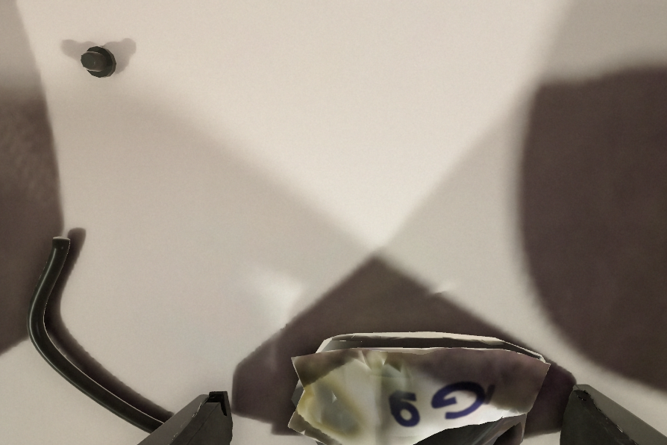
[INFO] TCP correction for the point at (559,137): right: 1 inch and up: 2 inches
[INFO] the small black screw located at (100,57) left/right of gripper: left
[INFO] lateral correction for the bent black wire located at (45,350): left
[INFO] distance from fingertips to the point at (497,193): 2 inches
